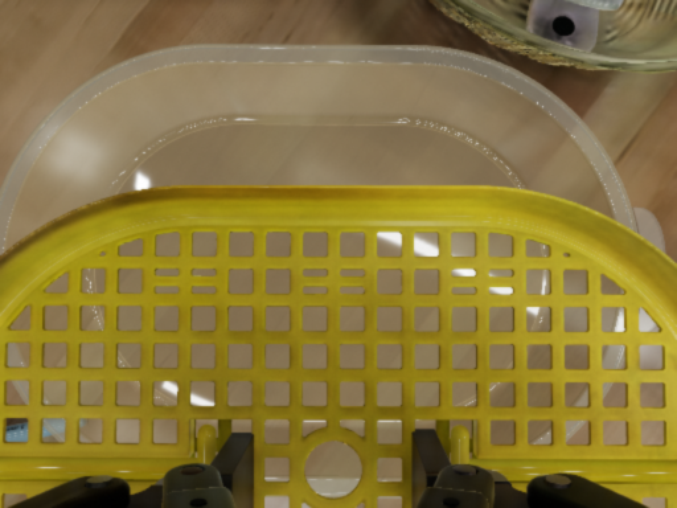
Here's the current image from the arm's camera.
1. Which has the larger distance to the camera, the spot at pixel (583,24) or the spot at pixel (78,339)?
The spot at pixel (583,24).
2. Quick check: how far is the spot at pixel (627,306) from the yellow strainer at pixel (648,471) (centimeters)?
4.7 centimeters.
3. What is the direct line distance between the spot at pixel (74,494) and the spot at pixel (583,24) (centimeters)?
27.6 centimeters.
4. Please estimate how far the spot at pixel (78,339) lies from the spot at pixel (622,261). (in centimeters)
15.9 centimeters.
5. Which is at a greater distance from the camera, the yellow strainer at pixel (648,471) or the spot at pixel (74,494)?
The yellow strainer at pixel (648,471).
6. Can you tell if the spot at pixel (627,306) is closer to the camera than the spot at pixel (46,499)?
No.
7. Looking at this photo, what's the depth of the spot at pixel (622,498) (centimeters)?
10.7 centimeters.
